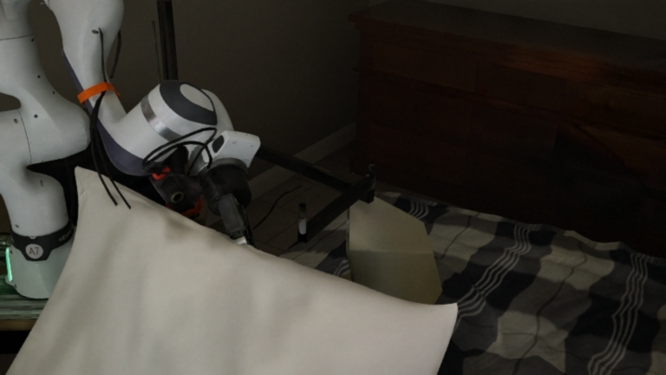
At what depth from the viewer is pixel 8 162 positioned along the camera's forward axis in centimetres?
133.2

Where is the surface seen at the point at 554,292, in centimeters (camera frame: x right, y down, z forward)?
(52.9, 25.0, 169.6)

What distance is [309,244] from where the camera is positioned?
195.8 centimetres

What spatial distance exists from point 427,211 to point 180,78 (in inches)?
51.86

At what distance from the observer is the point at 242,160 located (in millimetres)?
1165

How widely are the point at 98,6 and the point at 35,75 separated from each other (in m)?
0.275

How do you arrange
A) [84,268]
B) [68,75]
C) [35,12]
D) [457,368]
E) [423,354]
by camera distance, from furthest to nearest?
[68,75], [35,12], [457,368], [84,268], [423,354]

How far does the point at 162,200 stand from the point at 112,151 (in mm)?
598

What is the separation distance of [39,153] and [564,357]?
3.751 feet

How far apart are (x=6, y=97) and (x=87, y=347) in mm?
1489

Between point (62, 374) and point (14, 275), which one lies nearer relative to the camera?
point (62, 374)

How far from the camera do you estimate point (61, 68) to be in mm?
2411

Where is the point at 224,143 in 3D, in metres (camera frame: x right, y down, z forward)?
(-0.171, -0.069, 1.118)

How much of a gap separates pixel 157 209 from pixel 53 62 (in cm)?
149.6

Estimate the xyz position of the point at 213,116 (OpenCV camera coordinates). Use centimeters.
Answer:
(-19.6, -11.6, 116.7)

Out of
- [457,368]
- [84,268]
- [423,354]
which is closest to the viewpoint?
[423,354]

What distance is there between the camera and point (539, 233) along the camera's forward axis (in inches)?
76.90

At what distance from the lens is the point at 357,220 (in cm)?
141.8

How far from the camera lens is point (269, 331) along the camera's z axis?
38.26 inches

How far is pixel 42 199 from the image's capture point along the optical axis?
139.6 centimetres

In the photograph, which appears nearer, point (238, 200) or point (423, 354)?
point (423, 354)

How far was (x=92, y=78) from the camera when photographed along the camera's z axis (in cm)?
117.5
